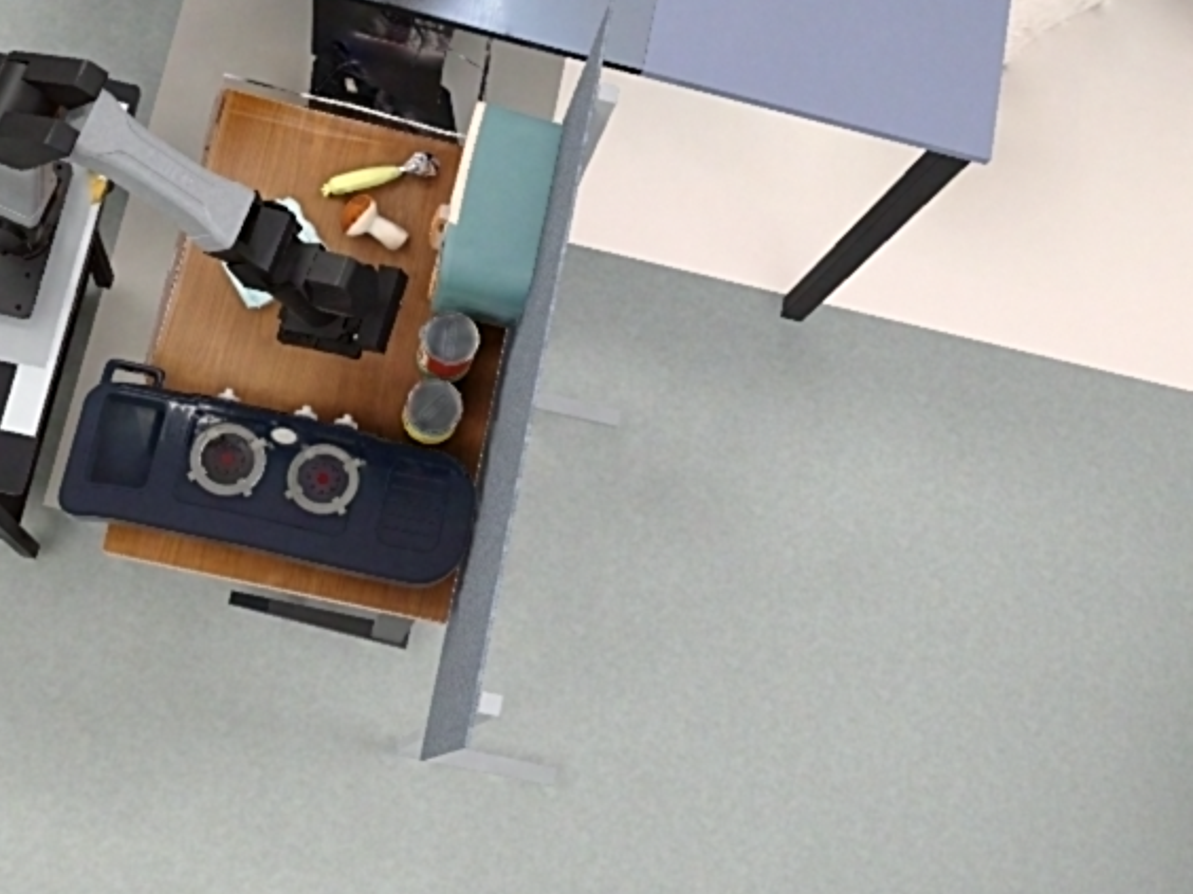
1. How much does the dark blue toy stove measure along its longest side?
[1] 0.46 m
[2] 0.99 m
[1]
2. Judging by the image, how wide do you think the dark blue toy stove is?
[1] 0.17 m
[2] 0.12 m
[1]
